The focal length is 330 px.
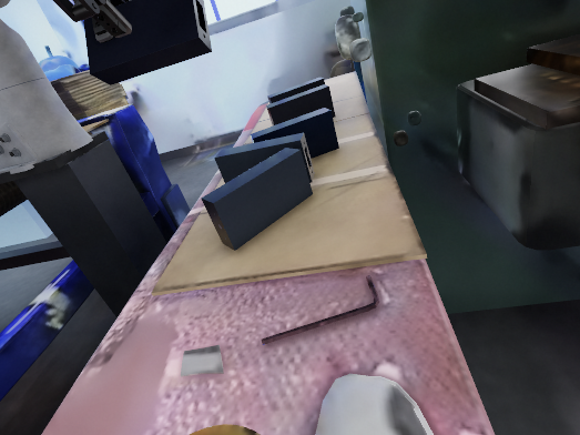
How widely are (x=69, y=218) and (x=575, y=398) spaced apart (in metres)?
1.229

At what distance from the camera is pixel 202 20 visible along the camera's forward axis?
41.0cm

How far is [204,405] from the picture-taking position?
10.92 inches

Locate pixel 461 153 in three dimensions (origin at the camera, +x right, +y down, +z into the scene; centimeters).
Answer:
(39.0, -14.6, 74.6)

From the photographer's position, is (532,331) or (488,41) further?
(532,331)

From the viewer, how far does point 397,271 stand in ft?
1.119

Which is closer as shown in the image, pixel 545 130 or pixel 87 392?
pixel 87 392

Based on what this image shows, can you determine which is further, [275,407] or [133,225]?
[133,225]

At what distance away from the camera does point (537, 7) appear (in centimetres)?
62.8

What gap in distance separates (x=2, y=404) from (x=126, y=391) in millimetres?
1481

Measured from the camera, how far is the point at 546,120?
0.432 metres

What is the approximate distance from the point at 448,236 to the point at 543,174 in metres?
0.484

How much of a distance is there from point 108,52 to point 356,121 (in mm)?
514

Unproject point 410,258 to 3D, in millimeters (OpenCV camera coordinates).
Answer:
(126, 42, 347)

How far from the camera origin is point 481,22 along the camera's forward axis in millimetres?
650

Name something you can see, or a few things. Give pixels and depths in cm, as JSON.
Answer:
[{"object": "cardboard sheet", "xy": [326, 229], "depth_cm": 42.9}, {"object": "small grey rectangle", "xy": [192, 365], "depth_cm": 31.1}, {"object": "dark blue box", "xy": [177, 27], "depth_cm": 38.1}]

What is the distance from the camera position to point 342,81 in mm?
1093

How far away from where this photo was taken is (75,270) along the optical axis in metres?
0.883
